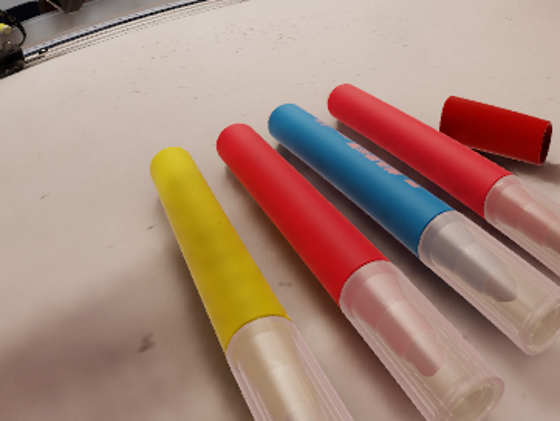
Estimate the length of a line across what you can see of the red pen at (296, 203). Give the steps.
Physical size ≈ 1.4 cm
Opposite edges: (273, 223), (315, 188)
Apparent size = √((315 - 273)² + (223 - 188)²) = 55 px
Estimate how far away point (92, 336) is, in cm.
12.1
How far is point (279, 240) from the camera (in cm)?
14.2
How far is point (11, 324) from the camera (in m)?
0.128
